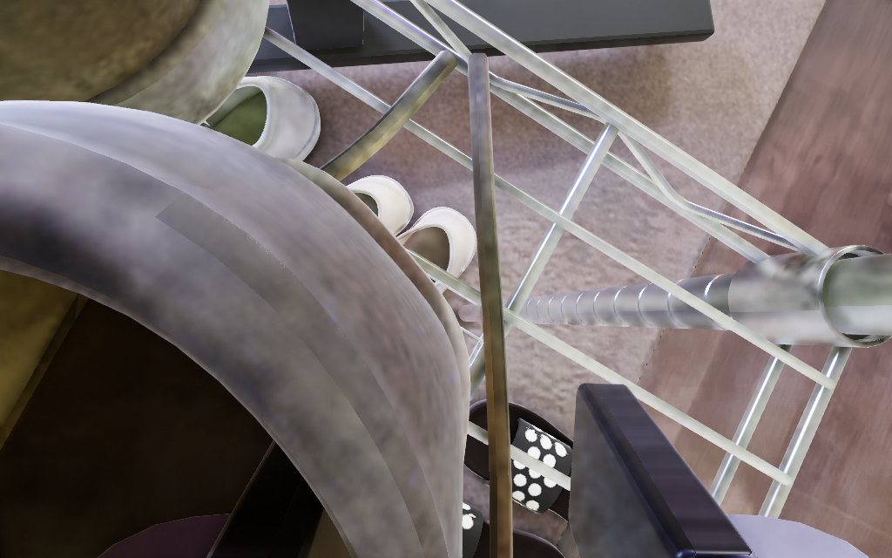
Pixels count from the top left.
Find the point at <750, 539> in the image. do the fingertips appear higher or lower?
Higher
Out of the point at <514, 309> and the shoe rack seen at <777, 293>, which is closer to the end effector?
The point at <514, 309>
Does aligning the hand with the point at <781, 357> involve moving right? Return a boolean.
True
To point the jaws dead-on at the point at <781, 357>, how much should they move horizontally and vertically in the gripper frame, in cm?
Right by 9.1 cm, down by 1.1 cm
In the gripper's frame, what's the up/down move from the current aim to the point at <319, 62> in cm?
Up by 6.8 cm
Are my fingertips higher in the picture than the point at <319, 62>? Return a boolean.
False
